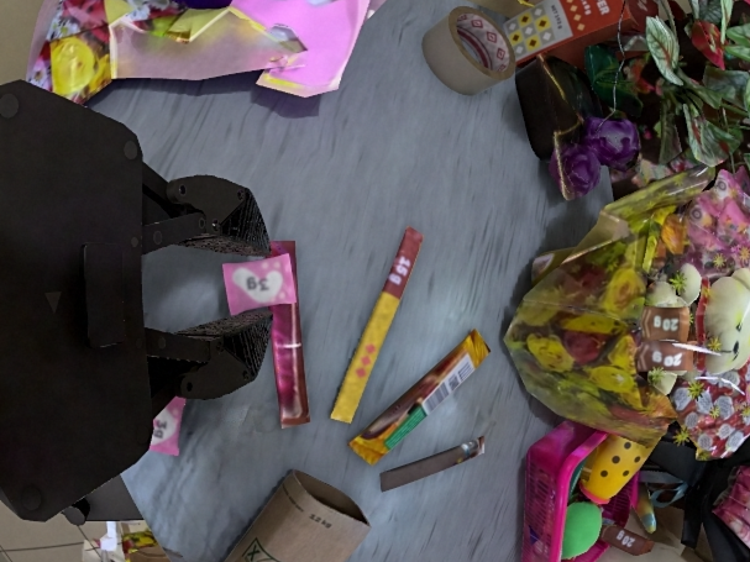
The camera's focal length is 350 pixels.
Q: Which vertical way does the arm shift, in its camera's picture, to aim straight at the brown cardboard tube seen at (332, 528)?
A: down
Q: Estimate depth: the pink paper seen at (337, 10). In cm, please. Roughly is fine. Digits only.
A: 20
Q: What's the left-right and up-down distance between where the gripper is pointing and the wrapped teddy bear bouquet seen at (699, 362), in cm? Roughly is fine.
A: 34 to the right and 6 down
Q: Alignment to the pink paper seen at (337, 10), two components please: lateral and vertical. In cm, please. Roughly is fine.
A: 3 to the right and 21 up
Q: For this image, determine the depth of the wrapped teddy bear bouquet seen at (699, 362). In cm, please. Roughly is fine. Digits only.
A: 23
Q: Is the brown cardboard tube right of the gripper or left of it?
A: right
